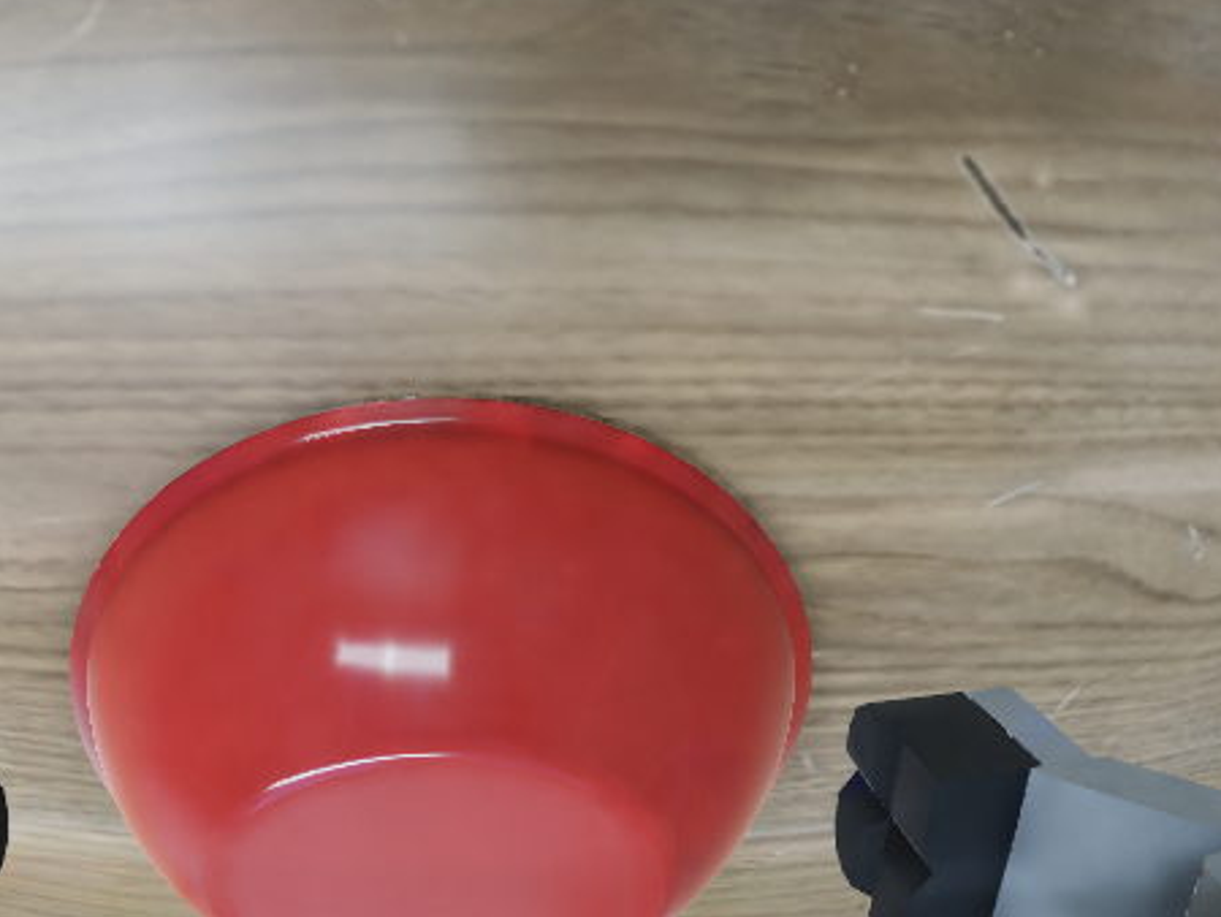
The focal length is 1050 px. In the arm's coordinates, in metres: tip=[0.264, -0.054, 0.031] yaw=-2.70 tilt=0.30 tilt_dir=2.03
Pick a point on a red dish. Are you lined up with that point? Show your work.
Red dish: pixel (538, 644)
Where the gripper would land: (425, 318)
Error right in the image ≈ 0.018 m
Error up in the image ≈ -0.042 m
Image right, in the arm's axes = (cos(yaw), sin(yaw)) = (cos(-2.70), sin(-2.70)) = (-0.904, -0.427)
Image up, in the arm's axes = (-sin(yaw), cos(yaw)) = (0.427, -0.904)
Move = error right × image right + error up × image up = 0.018 × (-0.904, -0.427) + (-0.042) × (0.427, -0.904) = (-0.034, 0.030) m
Target = tip + move = (0.264, -0.054) + (-0.034, 0.030) = (0.230, -0.024) m
Length of the move = √((-0.034)² + 0.030²) = 0.045 m
Lined up (within 0.02 m)? 0.045 ≥ 0.02, so no
